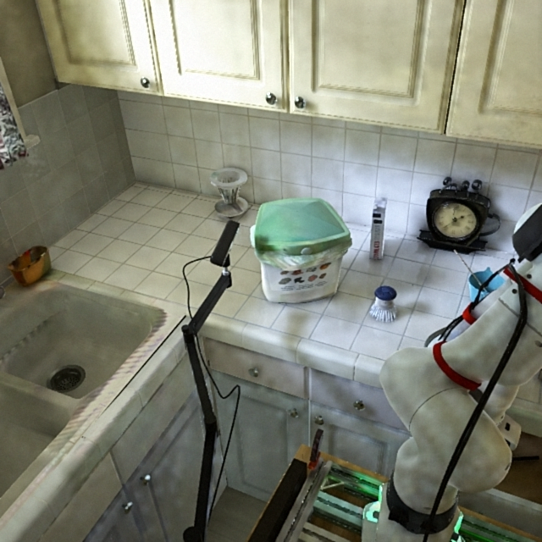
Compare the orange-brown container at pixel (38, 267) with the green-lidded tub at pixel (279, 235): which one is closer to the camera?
the green-lidded tub

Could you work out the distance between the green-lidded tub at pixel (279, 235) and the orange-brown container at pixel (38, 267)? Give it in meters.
0.78 m

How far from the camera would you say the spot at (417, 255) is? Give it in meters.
1.75 m

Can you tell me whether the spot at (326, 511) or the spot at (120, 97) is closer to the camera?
the spot at (326, 511)

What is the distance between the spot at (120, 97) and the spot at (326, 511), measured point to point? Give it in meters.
1.56 m

